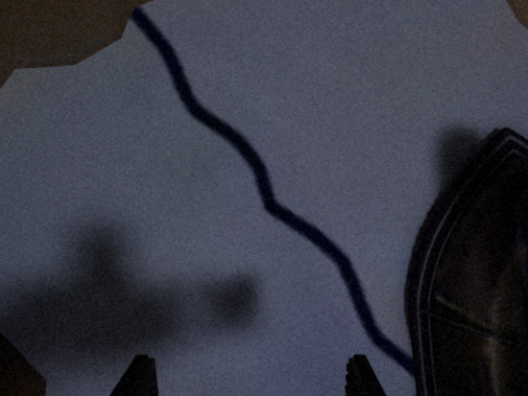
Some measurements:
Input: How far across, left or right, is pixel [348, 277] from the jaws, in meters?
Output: right by 0.058
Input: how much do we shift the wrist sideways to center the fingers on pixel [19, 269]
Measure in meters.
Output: left by 0.161
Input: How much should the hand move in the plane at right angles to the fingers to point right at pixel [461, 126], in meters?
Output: right by 0.135; up by 0.089
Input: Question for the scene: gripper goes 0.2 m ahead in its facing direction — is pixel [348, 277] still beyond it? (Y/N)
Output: N
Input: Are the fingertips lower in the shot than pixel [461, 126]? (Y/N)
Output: Y
